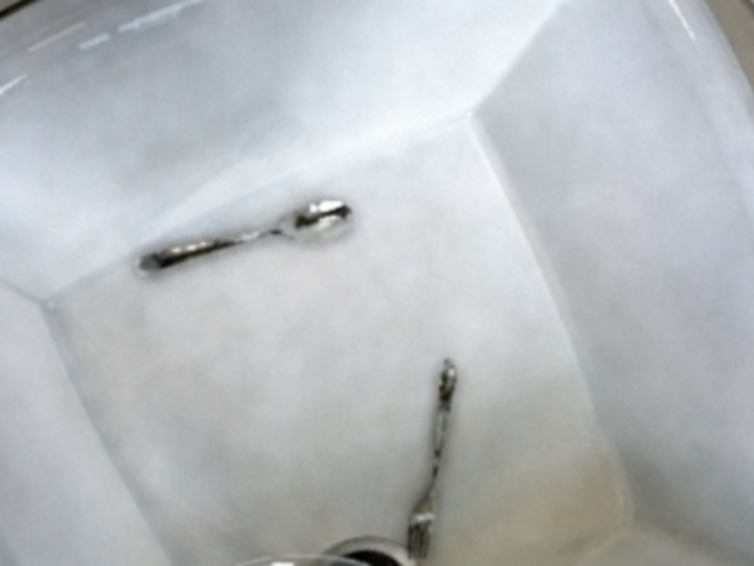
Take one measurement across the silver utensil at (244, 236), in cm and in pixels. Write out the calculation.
Actual span ≈ 17.3 cm
Edge pixels: (138, 258), (353, 215)
Apparent span = √((353 − 138)² + (258 − 215)²) = 219 px
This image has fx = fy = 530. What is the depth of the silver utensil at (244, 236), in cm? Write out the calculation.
Distance = focal length × actual span / apparent span = 530 × 17.3 / 219 = 41.9 cm
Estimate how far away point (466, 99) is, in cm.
39.5
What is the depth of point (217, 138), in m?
0.278
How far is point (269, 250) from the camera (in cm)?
40.7
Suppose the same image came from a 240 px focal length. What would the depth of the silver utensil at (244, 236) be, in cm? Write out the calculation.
Distance = focal length × actual span / apparent span = 240 × 17.3 / 219 = 19.0 cm
